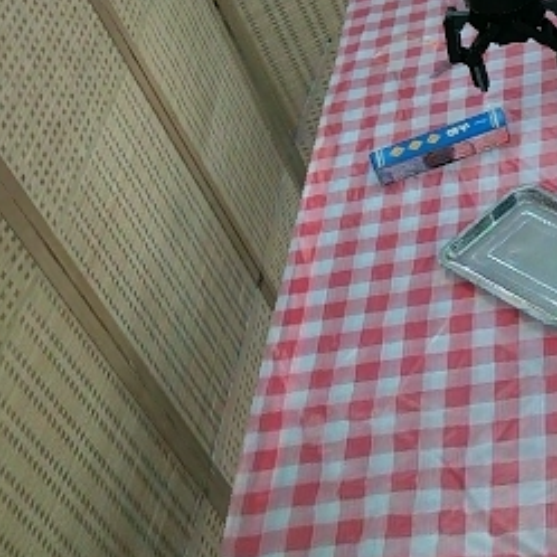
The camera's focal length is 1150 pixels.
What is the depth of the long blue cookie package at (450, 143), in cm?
175.8
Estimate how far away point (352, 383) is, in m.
1.47
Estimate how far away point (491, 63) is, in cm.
193.3
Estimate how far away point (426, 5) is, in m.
2.15
